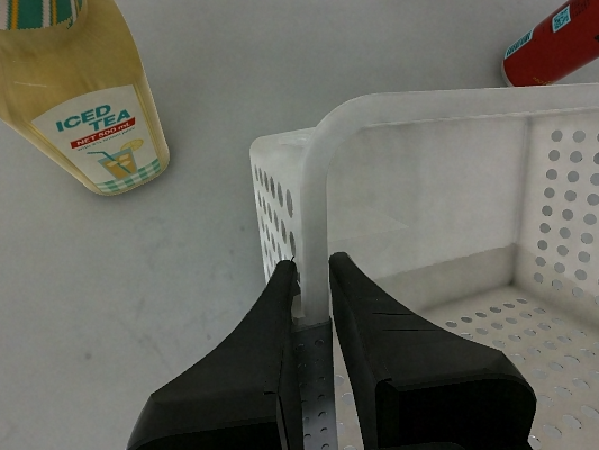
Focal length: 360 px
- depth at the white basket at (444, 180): 268 millimetres
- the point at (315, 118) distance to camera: 307 millimetres
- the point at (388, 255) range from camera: 269 millimetres
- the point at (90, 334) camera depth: 242 millimetres
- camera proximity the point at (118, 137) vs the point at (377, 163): the point at (118, 137)
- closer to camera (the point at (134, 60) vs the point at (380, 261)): the point at (134, 60)
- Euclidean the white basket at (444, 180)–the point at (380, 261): 79 millimetres
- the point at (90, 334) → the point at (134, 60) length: 181 millimetres
